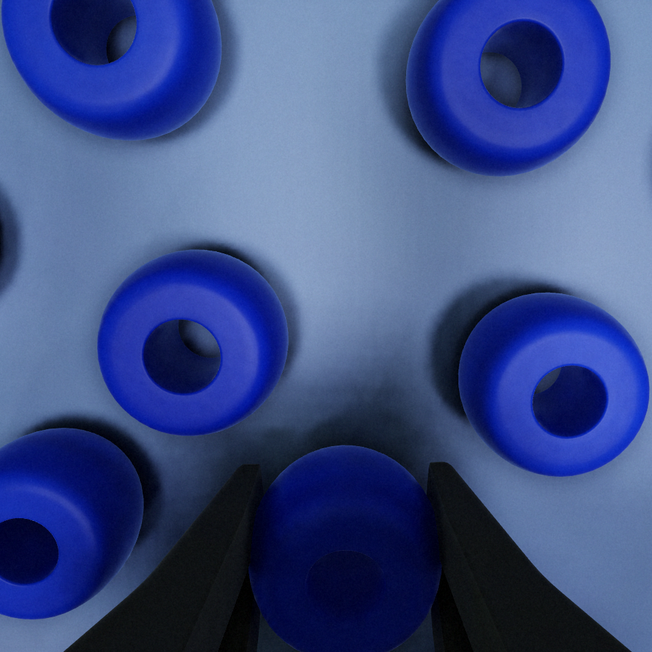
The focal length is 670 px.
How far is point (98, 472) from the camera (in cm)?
10.6
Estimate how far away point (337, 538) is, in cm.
8.9
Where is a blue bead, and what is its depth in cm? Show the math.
Pixel: (335, 589)
Edges: (251, 548), (438, 548)
Span in pixels = 438 − 251 = 187 px
Real span ≈ 2.5 cm
Distance from the camera = focal length × real span / span in pixels = 670 × 2.5 / 187 = 9.0 cm
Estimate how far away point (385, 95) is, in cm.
11.0
